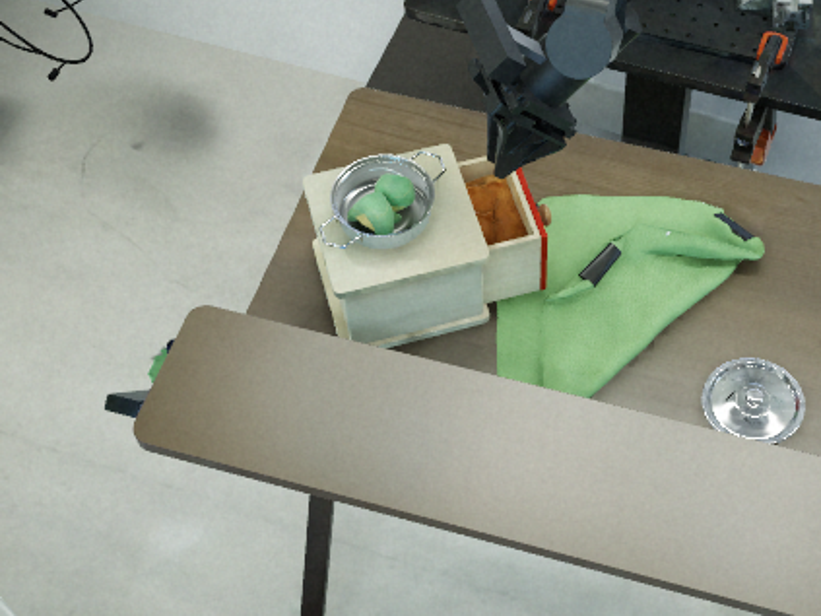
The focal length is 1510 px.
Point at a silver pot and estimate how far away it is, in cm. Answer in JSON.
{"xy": [410, 226], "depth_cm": 144.3}
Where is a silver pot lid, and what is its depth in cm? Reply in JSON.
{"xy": [779, 403], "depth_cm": 145.3}
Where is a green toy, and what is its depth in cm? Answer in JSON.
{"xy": [389, 191], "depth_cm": 142.6}
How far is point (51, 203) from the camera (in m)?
2.522
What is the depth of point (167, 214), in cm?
250.5
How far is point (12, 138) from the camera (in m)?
2.605
